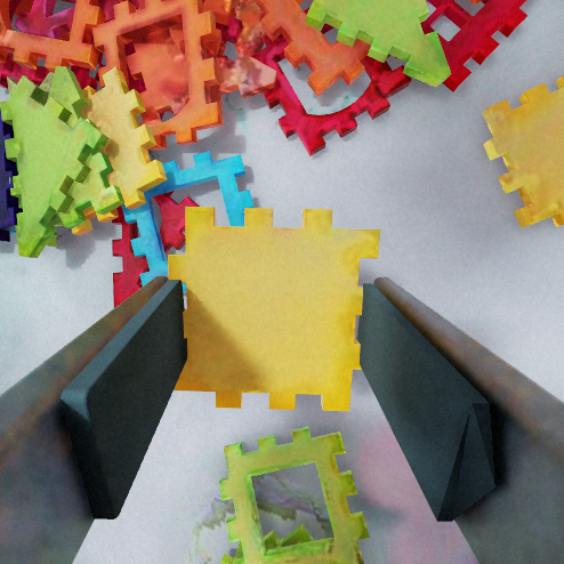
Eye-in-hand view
The z-distance from the camera to the surface at (365, 250) is 7.5 cm.
The z-distance from the camera to the surface at (102, 55) is 12.9 cm.
The z-distance from the camera to the surface at (63, 166) is 10.8 cm.
The z-distance from the camera to the surface at (448, 41) is 12.3 cm.
The z-distance from the camera to the surface at (335, 55) is 12.0 cm.
The z-distance from the camera to the surface at (202, 346) is 7.5 cm.
